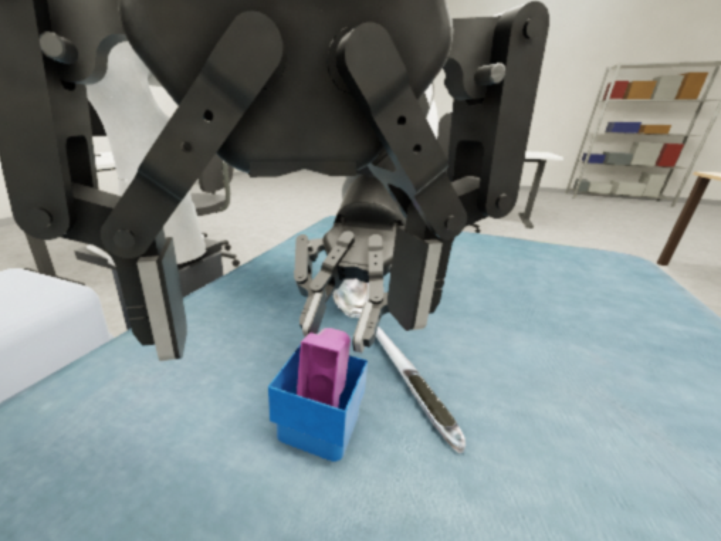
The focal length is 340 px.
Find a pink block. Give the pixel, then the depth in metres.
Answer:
(322, 369), 0.274 metres

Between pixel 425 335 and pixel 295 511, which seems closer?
pixel 295 511

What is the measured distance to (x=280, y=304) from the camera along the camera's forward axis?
474 millimetres

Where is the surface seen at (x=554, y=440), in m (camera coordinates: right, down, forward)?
(0.159, 0.145, 0.307)

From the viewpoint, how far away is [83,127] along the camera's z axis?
8.4 cm

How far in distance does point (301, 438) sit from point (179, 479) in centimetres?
9.4

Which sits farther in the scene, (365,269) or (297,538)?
(365,269)

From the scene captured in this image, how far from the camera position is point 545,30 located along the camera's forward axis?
0.339 ft

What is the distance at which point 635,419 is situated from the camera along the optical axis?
342 mm

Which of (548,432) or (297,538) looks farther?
(548,432)

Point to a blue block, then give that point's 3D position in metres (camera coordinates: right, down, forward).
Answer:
(298, 421), at (-0.049, 0.115, 0.249)

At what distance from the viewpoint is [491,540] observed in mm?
225

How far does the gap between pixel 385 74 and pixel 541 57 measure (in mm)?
51

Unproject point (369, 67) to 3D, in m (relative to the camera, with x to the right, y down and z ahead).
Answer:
(0.001, -0.048, 0.083)

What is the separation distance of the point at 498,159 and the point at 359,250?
0.209 metres

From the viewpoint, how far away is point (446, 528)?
0.742ft

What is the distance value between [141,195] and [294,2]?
59 mm

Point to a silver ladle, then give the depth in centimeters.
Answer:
[444,428], 29.3 centimeters

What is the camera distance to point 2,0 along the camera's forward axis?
5.9 centimetres

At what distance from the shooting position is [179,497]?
0.706ft
